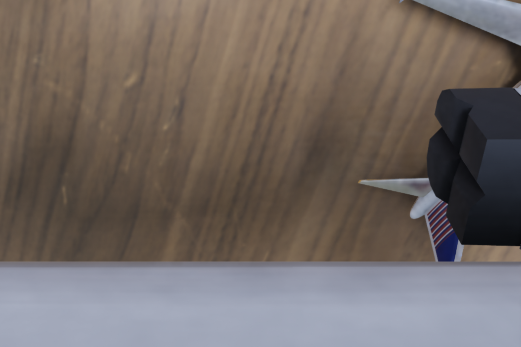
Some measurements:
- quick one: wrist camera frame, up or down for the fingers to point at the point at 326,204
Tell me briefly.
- Down, toward the point at 326,204.
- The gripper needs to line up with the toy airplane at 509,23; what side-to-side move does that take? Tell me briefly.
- About 9.7 centimeters to the right.
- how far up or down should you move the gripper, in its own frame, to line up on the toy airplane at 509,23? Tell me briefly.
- Move 2.1 centimeters down.
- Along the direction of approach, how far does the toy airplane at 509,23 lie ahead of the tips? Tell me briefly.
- That'd be 9.5 centimeters.
